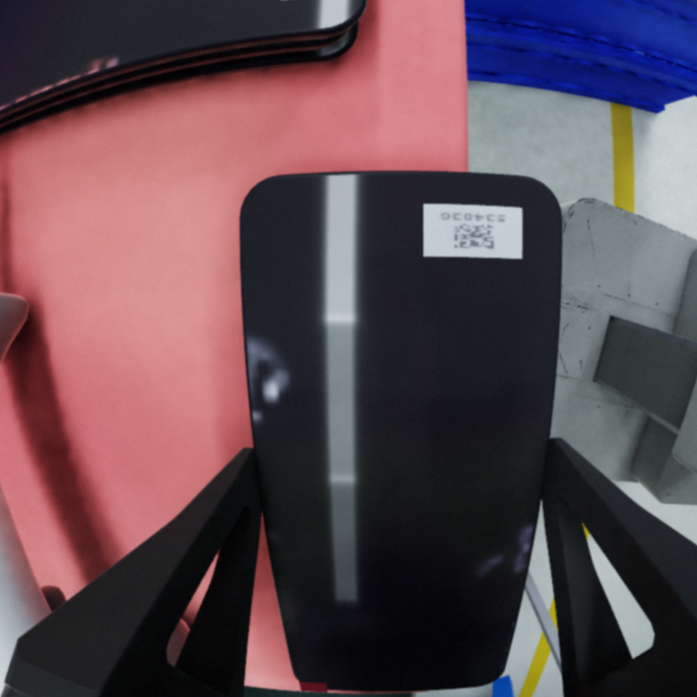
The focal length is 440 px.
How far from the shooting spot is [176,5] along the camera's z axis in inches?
3.17

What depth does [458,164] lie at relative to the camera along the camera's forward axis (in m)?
0.109

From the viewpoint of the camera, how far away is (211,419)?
5.06 inches

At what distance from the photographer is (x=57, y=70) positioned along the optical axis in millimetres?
85

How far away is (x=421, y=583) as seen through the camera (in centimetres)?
11.2

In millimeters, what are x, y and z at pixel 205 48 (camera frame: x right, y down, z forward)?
(-36, -71, 84)

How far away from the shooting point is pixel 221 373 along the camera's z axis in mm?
125

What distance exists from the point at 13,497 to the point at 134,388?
95mm

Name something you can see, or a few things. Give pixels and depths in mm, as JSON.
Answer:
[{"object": "black phone screen", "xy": [391, 405], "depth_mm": 103}]

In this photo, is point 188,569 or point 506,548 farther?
point 506,548

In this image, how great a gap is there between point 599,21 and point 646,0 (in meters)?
0.113

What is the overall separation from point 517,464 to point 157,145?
135 mm

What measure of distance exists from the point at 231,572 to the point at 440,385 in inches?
2.69

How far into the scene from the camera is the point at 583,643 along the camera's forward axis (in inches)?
2.93

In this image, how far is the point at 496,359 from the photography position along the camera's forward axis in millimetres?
98

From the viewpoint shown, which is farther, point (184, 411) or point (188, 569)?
point (184, 411)

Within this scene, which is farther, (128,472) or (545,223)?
(128,472)

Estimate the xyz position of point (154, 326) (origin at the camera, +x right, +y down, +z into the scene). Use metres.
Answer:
(-0.059, -0.007, 0.124)
